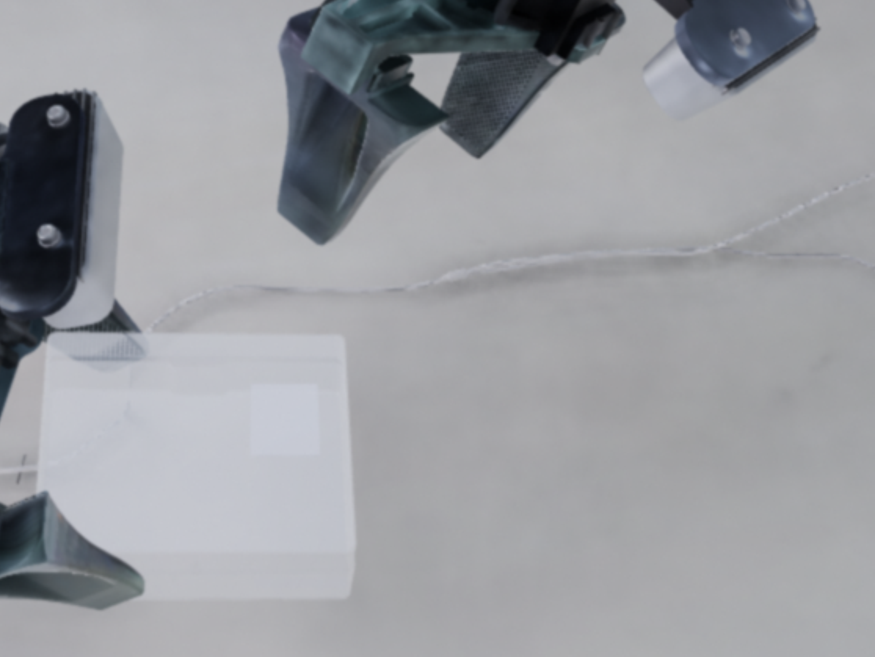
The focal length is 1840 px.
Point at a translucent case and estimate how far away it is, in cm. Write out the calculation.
Location: (239, 461)
Edges: (37, 465), (352, 467)
Apparent size = √((352 - 37)² + (467 - 465)²) = 315 px
Actual size ≈ 10.8 cm
Distance from the camera = focal length · actual size / apparent size = 1840 · 10.8 / 315 = 63.1 cm
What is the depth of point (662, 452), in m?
0.719
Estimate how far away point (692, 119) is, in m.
0.825
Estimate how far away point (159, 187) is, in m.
0.804
